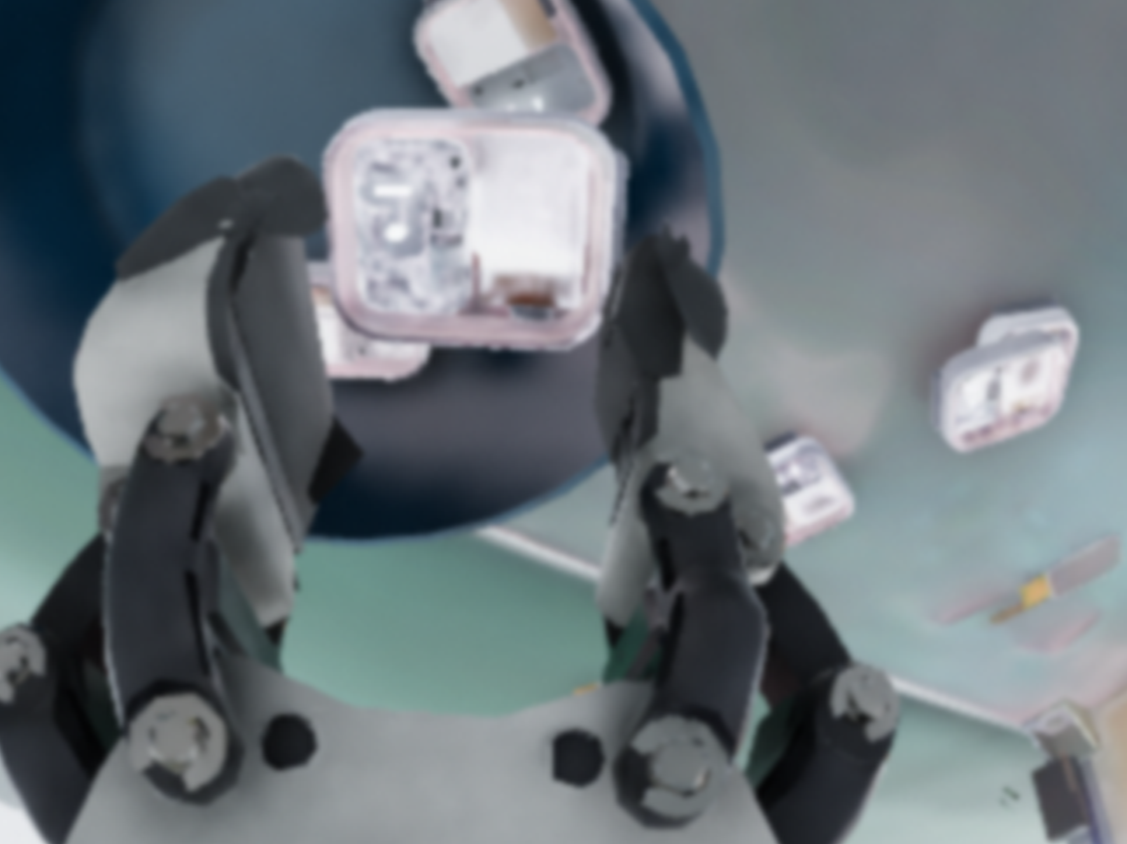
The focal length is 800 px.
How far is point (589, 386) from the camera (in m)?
0.20
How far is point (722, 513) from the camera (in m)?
0.08
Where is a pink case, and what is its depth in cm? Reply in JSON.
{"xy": [530, 225], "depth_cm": 12.2}
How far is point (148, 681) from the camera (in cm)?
6.3
